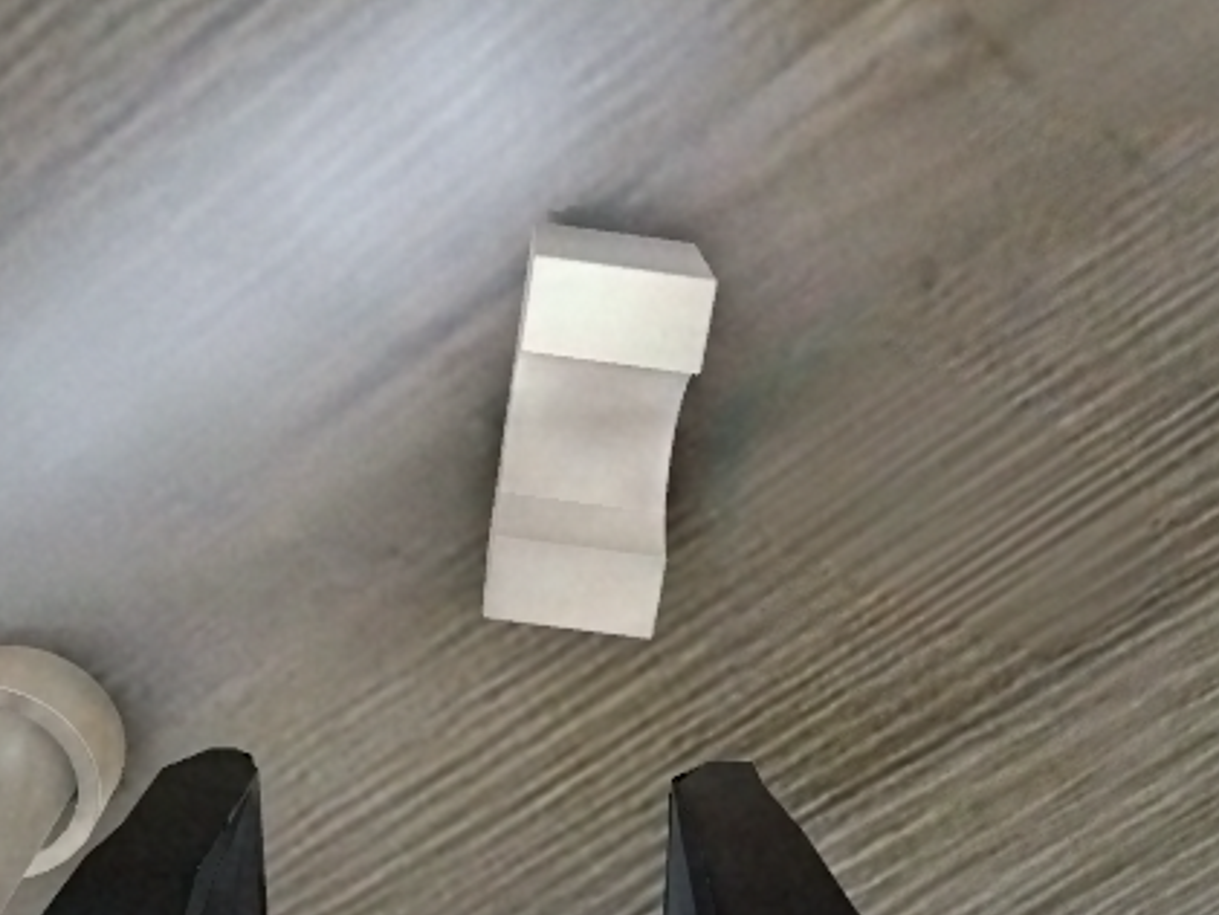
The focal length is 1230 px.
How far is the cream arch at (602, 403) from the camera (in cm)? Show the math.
True span ≈ 6.5 cm
Endpoints: (571, 628), (627, 234)
Span in the image = √((627 - 571)² + (628 - 234)²) = 398 px
Depth = focal length · true span / span in the image = 1230 · 6.5 / 398 = 20.1 cm
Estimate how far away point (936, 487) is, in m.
0.226
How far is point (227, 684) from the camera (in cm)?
23.7
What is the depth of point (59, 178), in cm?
21.2
